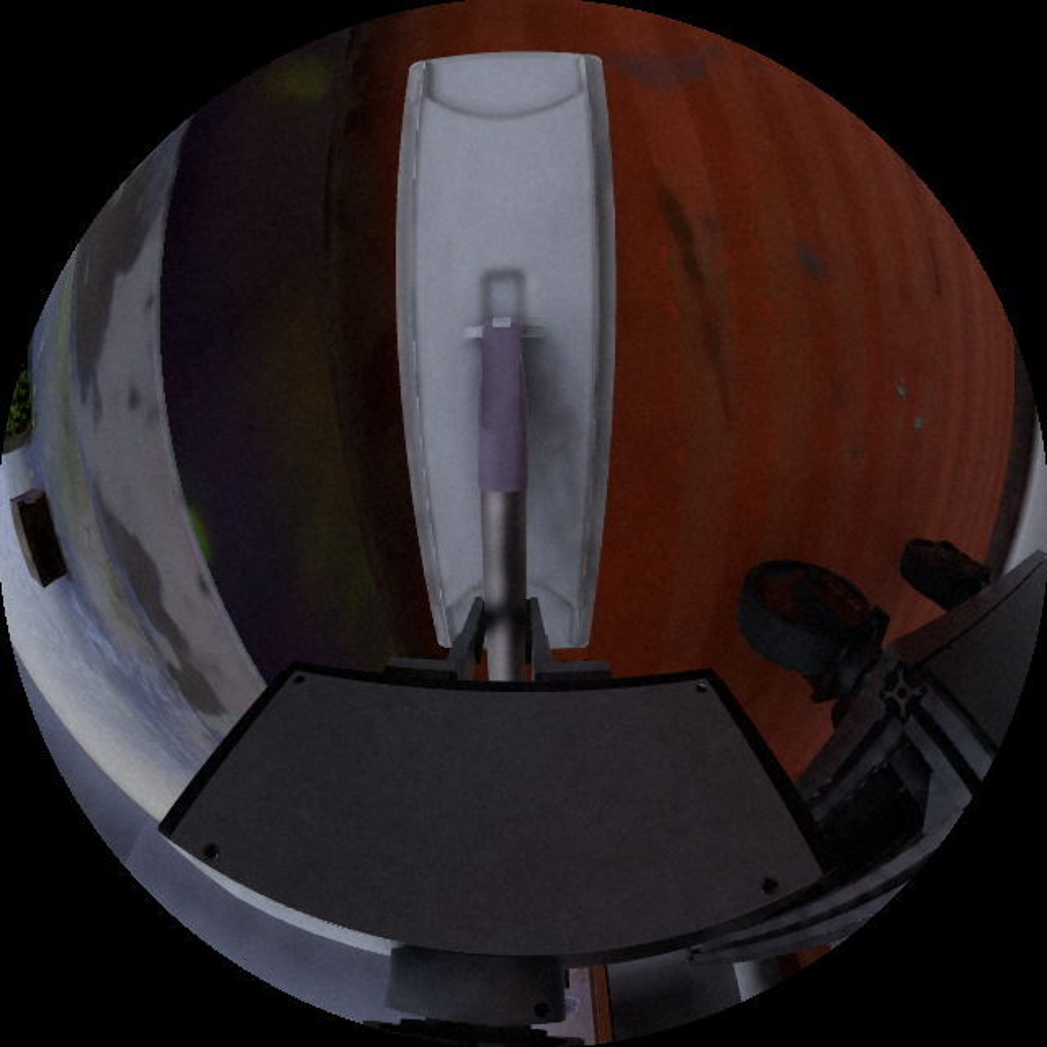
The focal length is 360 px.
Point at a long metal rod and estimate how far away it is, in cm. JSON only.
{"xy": [496, 403], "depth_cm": 14.9}
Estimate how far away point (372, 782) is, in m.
0.07
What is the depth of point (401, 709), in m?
0.09
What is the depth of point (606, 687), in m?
0.10
